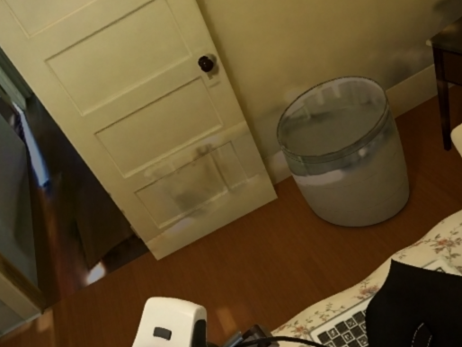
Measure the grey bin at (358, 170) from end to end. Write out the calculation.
Actual size: about 65.4 cm
Edge pixels: (321, 82), (366, 226)
Size in the image = sqrt((366 - 321)^2 + (226 - 82)^2) = 151 px
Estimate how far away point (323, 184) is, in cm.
181.8
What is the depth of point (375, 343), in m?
0.748
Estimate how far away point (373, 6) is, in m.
2.049
